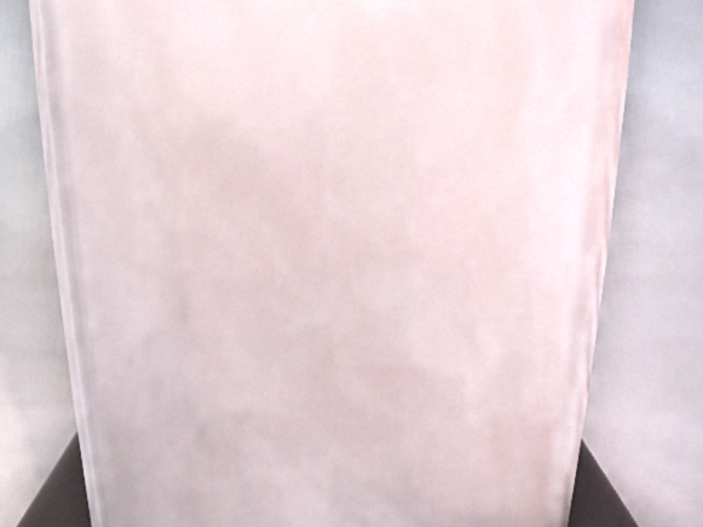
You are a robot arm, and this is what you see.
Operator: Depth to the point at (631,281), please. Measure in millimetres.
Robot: It's 111 millimetres away.
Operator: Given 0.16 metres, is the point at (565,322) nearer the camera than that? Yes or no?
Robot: yes
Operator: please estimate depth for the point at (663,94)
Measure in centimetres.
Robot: Around 9.3 centimetres.
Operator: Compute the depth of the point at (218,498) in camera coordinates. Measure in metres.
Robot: I'd say 0.083 metres.
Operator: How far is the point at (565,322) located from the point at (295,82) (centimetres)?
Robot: They're about 2.1 centimetres apart.
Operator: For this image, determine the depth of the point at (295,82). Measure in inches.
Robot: 2.7 inches, roughly.
